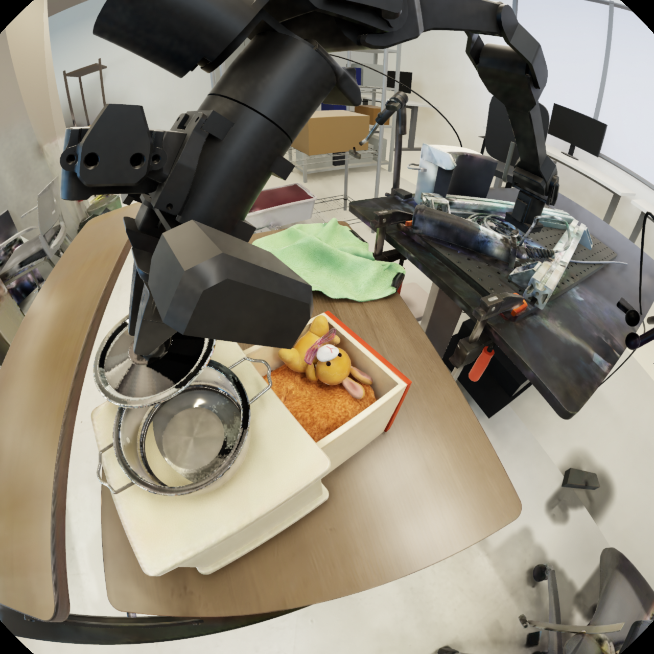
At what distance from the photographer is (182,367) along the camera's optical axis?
0.17m

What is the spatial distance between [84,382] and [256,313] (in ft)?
5.20

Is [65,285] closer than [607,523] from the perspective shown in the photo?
Yes

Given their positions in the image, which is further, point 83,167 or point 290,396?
point 290,396

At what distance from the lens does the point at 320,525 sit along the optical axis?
24.3cm

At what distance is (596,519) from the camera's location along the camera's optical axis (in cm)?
67.8

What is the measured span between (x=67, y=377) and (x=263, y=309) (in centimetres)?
23.8

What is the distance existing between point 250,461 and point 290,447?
0.03 metres

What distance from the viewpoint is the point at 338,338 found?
0.907ft

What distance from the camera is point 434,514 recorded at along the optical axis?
0.24 metres

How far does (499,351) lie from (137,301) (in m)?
1.18

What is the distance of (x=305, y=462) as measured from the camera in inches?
7.14

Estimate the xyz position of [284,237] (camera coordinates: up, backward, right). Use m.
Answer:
(0.178, -0.584, -0.084)

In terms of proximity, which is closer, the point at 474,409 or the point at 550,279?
the point at 550,279

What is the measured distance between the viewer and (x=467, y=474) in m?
0.27

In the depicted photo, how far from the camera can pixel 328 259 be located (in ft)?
1.63

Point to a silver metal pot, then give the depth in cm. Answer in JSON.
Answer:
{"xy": [213, 442], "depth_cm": 18.8}

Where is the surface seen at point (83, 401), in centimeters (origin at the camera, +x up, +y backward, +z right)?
(-34.8, -106.8, -114.1)
